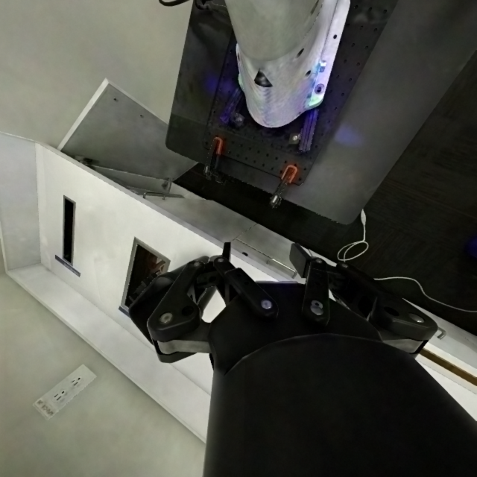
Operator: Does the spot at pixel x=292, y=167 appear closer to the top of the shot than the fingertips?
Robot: Yes.
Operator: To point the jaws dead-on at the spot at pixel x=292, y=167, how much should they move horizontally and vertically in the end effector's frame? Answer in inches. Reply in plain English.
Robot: Move 4.3 inches to the right and 3.9 inches up.
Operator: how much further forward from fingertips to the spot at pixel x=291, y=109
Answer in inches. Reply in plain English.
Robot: The spot at pixel x=291, y=109 is 8.1 inches ahead.
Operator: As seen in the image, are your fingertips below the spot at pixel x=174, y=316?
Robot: No.
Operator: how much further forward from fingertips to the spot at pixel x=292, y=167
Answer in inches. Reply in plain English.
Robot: The spot at pixel x=292, y=167 is 9.2 inches ahead.
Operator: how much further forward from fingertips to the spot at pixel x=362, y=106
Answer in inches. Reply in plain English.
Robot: The spot at pixel x=362, y=106 is 9.2 inches ahead.
